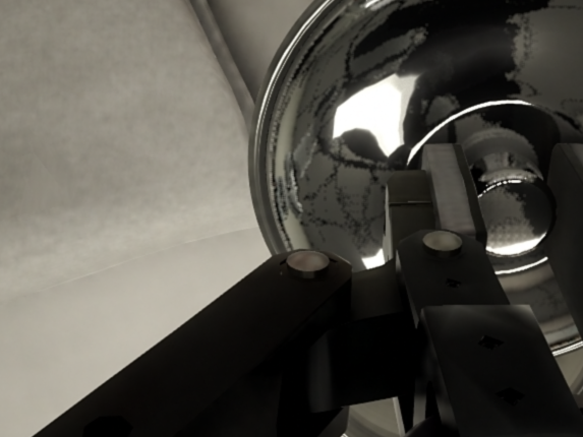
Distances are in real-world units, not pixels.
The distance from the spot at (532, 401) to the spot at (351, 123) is 89 mm.
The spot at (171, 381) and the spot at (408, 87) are 83 mm apart.
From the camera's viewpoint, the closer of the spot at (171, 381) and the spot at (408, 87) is the spot at (171, 381).
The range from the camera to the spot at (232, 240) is 321 mm.
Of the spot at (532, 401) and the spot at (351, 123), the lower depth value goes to the spot at (532, 401).
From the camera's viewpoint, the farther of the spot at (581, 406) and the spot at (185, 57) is the spot at (185, 57).
